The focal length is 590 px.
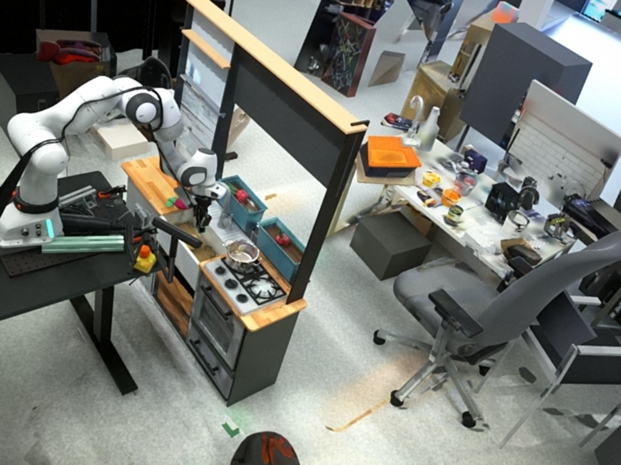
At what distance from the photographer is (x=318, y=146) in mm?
2022

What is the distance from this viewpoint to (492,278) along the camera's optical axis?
355.3cm

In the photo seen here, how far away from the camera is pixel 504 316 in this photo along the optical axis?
2.33m

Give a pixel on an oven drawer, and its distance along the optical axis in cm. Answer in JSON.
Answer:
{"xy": [210, 366], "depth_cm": 247.5}

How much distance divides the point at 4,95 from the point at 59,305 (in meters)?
1.43

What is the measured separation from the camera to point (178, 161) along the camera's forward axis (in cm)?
221.2

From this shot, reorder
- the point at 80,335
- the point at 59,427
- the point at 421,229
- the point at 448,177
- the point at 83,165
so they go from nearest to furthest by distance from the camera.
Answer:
the point at 59,427 < the point at 80,335 < the point at 448,177 < the point at 83,165 < the point at 421,229

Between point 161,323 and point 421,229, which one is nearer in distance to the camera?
point 161,323

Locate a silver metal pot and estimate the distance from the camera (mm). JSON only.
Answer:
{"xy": [245, 258], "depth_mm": 2395}

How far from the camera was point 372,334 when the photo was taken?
3084 millimetres

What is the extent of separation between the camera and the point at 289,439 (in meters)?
2.50

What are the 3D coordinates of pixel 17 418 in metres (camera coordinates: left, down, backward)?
(1.141, 0.725, -2.290)

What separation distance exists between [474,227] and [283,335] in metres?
1.20

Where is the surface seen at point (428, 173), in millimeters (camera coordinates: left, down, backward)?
(-650, -326, -3238)

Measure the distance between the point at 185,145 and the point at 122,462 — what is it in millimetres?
1375

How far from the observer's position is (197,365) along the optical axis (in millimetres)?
2675

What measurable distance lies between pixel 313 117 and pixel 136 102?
22.75 inches

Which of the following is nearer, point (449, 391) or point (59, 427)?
point (59, 427)

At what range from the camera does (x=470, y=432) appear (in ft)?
9.05
